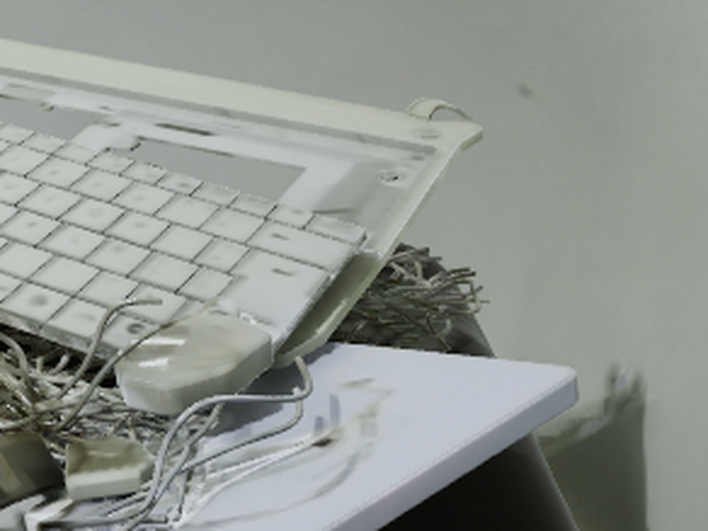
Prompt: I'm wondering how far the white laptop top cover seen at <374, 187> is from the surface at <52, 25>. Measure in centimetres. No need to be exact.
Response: 35

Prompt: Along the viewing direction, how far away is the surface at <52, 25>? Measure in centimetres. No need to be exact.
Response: 80

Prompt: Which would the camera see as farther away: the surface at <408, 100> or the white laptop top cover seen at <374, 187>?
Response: surface at <408, 100>

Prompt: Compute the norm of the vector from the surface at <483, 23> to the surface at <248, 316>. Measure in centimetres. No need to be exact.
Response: 49

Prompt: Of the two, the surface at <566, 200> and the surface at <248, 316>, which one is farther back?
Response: surface at <566, 200>

